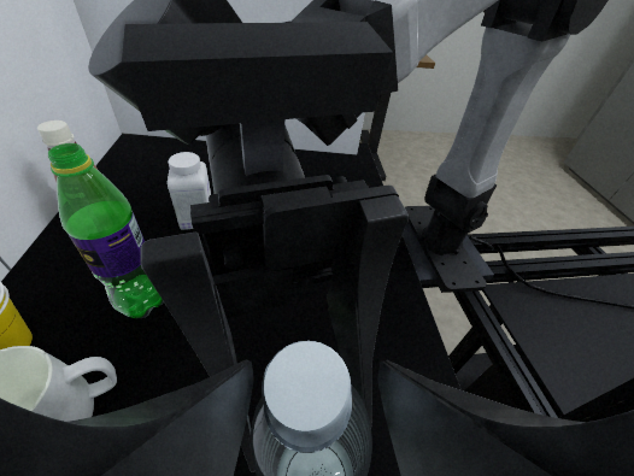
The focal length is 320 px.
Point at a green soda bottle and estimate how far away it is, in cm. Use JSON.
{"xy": [116, 229], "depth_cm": 31.7}
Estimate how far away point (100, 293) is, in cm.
44.2
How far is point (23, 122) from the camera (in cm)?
48.0
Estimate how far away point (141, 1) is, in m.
0.155
